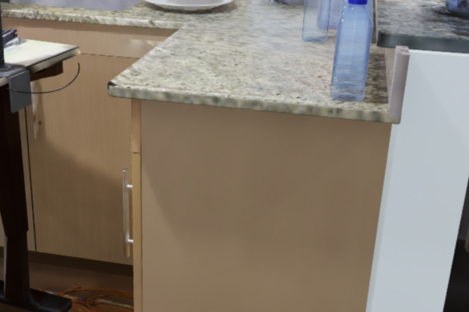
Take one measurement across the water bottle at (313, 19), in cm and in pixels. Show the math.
Physical size ≈ 5.7 cm
Edge pixels: (303, 19), (328, 21)
Size in the image = √((328 - 303)² + (21 - 19)²) = 25 px
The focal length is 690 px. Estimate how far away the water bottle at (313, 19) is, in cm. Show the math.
Depth = focal length × physical size / size in the image = 690 × 5.7 / 25 = 157.3 cm
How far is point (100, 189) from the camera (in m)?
2.025
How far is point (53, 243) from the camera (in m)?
2.134
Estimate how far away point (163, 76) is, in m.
1.305
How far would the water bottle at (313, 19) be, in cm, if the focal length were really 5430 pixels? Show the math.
Depth = focal length × physical size / size in the image = 5430 × 5.7 / 25 = 1238.0 cm
